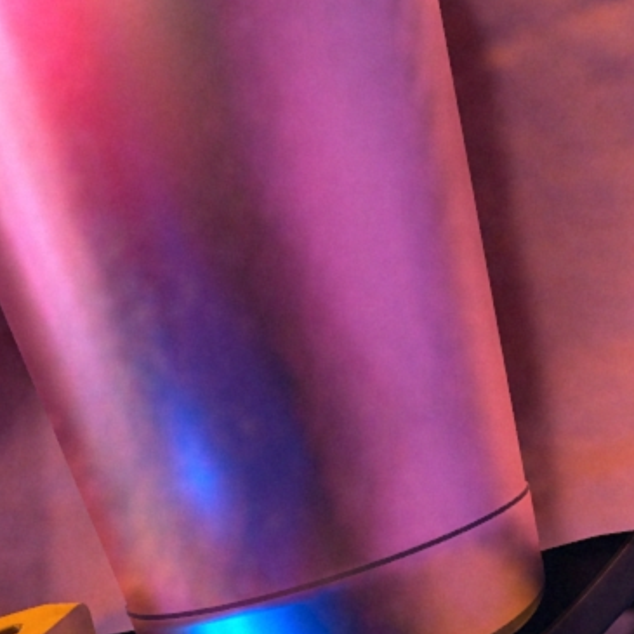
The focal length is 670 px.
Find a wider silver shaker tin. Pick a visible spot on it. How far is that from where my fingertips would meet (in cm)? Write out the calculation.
Where the fingertips would meet: at (375, 626), depth: about 9.7 cm
Wider silver shaker tin: at (169, 329), depth: about 7.0 cm
Ahead = object depth - fingertip depth = 7.0 - 9.7 = -2.7 cm
Right of the fingertips: about -2.2 cm
Down from the fingertips: about -4.0 cm
Distance = sqrt(ahead^2 + right^2 + down^2) = sqrt((-2.7)^2 + (-2.2)^2 + (-4.0)^2) = 5.3 cm
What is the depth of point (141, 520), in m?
0.08
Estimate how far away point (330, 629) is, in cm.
7.2
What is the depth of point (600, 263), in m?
0.14
